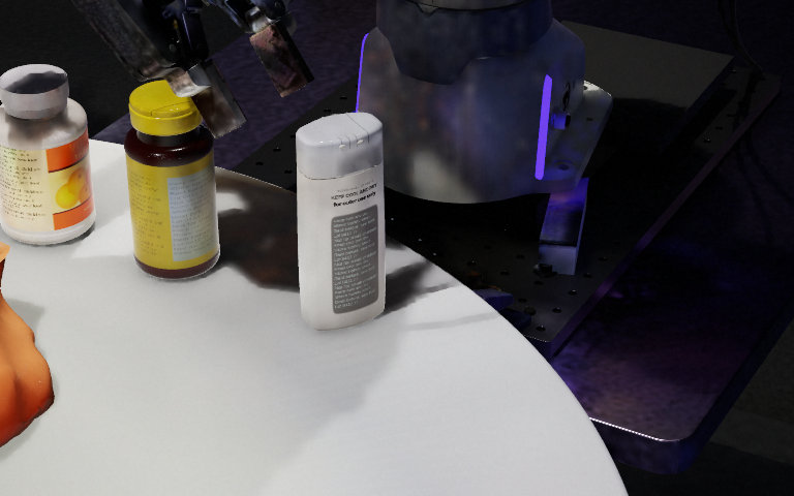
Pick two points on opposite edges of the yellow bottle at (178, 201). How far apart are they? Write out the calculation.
Real span ≈ 4.9 cm
Endpoints: (129, 204), (215, 199)
Span in the image = √((215 − 129)² + (204 − 199)²) = 86 px
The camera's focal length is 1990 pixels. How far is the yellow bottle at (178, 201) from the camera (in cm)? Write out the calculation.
Distance from the camera = focal length × real span ÷ span in the image = 1990 × 4.9 ÷ 86 = 113.4 cm
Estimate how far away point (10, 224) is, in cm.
116.8
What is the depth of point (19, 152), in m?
1.137
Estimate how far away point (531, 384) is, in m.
1.049
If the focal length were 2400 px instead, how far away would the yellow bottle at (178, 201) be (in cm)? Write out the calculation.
Distance from the camera = focal length × real span ÷ span in the image = 2400 × 4.9 ÷ 86 = 136.7 cm
